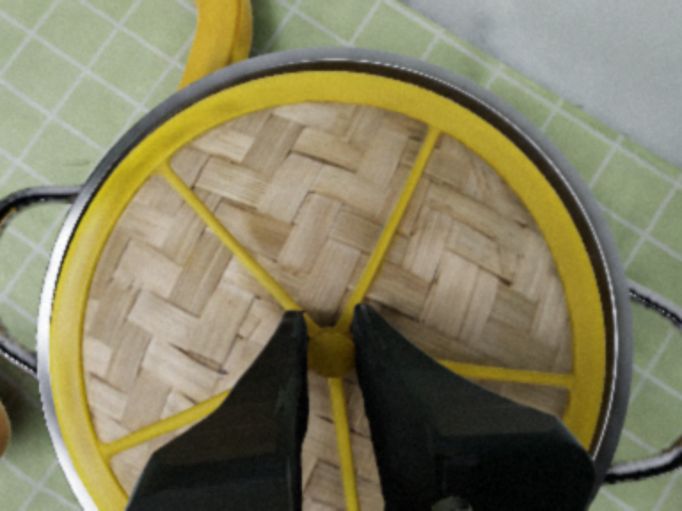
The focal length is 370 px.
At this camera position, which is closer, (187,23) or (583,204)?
(583,204)

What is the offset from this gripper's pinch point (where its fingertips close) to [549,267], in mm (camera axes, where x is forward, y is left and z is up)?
(34, -85, 19)

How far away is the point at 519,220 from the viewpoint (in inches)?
6.11

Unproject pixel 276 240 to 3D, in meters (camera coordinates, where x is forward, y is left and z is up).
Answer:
(0.134, 0.024, 0.006)

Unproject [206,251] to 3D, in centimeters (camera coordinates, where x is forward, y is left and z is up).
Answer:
(13.4, 5.0, 0.2)

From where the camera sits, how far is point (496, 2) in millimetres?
240

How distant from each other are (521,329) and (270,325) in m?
0.094

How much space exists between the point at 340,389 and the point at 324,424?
0.015 meters

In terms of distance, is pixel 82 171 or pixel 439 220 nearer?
pixel 439 220

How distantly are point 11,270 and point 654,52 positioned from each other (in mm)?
412

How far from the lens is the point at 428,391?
0.069m

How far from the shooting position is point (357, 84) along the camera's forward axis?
0.506ft

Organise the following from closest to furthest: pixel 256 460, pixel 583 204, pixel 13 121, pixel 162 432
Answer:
pixel 256 460, pixel 162 432, pixel 583 204, pixel 13 121

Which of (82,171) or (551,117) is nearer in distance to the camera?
(82,171)

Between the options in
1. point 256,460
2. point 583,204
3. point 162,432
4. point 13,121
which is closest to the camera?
point 256,460

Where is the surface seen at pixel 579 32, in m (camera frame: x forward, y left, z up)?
(0.230, -0.140, 0.132)

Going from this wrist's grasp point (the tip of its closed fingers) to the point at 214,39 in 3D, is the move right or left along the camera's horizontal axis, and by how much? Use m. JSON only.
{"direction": "left", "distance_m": 0.073}

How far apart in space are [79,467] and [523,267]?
7.45 inches

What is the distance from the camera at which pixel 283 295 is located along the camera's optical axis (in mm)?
126

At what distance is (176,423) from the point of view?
0.416 feet

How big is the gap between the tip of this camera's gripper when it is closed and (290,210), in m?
0.047

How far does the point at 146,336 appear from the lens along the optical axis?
13.2cm

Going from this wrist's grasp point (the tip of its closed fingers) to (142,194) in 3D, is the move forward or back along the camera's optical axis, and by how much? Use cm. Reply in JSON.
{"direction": "forward", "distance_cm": 2.5}

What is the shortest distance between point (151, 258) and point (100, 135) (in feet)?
0.541

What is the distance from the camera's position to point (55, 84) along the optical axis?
24.3cm

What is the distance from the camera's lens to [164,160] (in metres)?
0.146

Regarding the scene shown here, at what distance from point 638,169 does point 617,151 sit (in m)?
0.018
